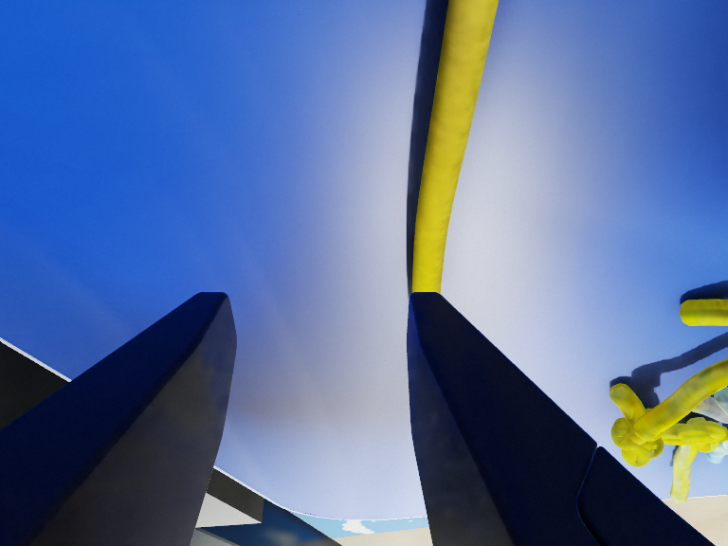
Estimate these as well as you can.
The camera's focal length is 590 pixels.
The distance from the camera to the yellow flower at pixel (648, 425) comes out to 8.7 inches.
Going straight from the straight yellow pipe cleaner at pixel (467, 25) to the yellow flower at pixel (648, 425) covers 7.2 inches.
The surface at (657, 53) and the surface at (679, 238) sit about 2.5 inches from each other.
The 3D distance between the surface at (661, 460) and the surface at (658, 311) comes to 6.3 inches.
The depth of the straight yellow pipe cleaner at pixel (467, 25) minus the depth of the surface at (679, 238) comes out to -2.5 inches.
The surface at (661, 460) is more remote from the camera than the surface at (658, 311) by 4.7 inches.
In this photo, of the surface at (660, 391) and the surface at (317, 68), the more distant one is the surface at (660, 391).
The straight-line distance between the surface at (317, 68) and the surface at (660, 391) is 7.7 inches.
